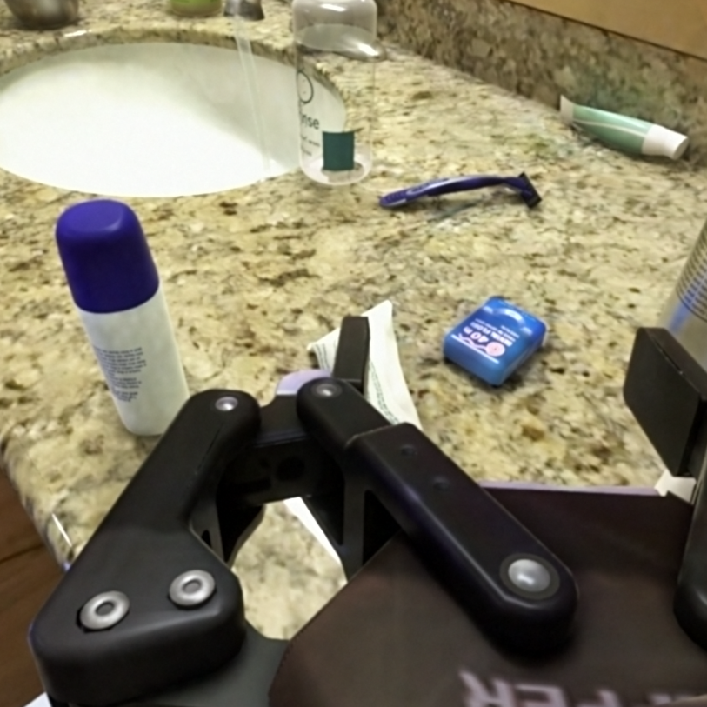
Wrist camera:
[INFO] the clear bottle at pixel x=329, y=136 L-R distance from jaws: Left by 3.1 inches.
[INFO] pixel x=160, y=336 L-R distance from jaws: Left by 5.1 inches.
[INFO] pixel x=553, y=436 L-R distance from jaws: Right by 2.2 inches.
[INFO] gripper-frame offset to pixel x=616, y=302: Right by 4.5 inches, then down by 2.9 inches, then forward by 8.5 inches.
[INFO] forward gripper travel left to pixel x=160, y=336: 3.4 inches.
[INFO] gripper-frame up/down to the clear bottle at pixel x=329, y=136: Up by 0.4 inches.
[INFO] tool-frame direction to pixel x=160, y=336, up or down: Down.
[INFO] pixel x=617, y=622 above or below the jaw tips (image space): Below.
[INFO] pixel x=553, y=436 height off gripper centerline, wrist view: Down by 4.2 inches.
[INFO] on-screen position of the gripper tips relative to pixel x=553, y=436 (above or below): Above.
